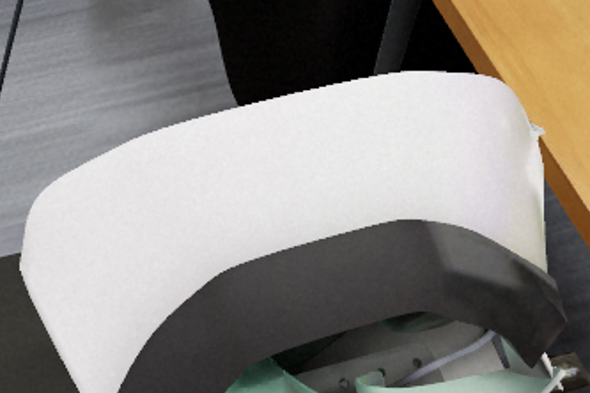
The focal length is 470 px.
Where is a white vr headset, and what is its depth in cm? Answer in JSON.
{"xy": [174, 248], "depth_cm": 13.4}
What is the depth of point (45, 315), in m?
0.141
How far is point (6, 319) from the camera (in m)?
0.351
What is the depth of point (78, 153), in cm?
142.6
